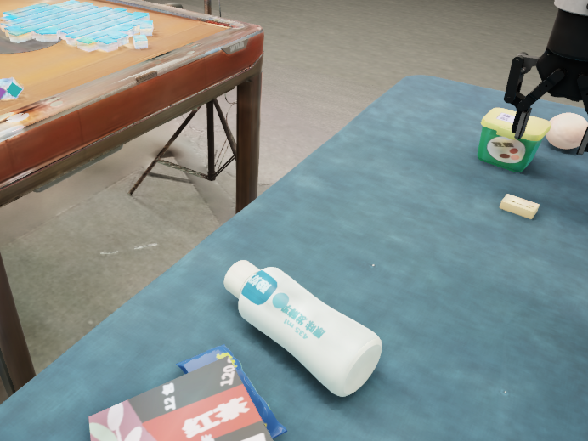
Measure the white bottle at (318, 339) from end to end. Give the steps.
Physical span ≈ 14.5 cm
Edge pixels: (242, 288), (370, 374)
Span in the image = √((370 - 242)² + (374 - 288)²) = 154 px
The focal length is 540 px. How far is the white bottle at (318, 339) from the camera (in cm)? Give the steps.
Depth = focal length · physical span / span in the image = 540 · 14.5 / 154 = 50.8 cm
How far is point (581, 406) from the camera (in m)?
0.493
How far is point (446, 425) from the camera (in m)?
0.475
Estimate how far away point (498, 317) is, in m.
0.584
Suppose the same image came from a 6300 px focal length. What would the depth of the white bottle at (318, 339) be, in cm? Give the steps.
Depth = focal length · physical span / span in the image = 6300 · 14.5 / 154 = 593.2 cm
